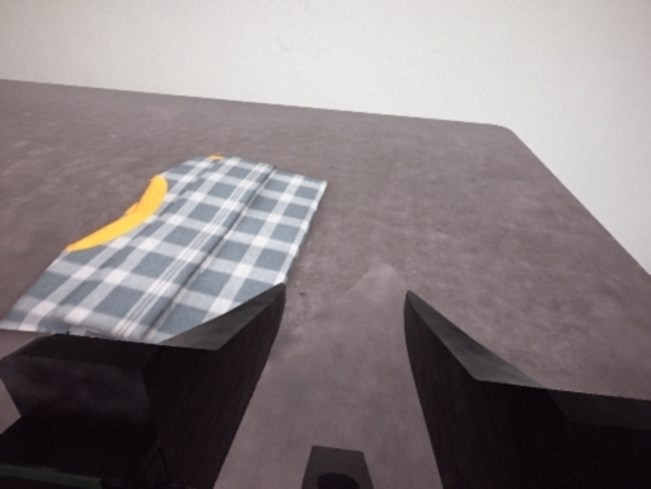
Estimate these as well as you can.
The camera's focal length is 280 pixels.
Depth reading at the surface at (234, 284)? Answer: 245 millimetres
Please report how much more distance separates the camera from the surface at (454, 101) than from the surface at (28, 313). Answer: 359 millimetres
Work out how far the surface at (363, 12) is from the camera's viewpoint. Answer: 497 millimetres
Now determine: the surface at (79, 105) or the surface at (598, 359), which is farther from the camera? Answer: The surface at (79, 105)
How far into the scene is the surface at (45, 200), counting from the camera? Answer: 333 millimetres
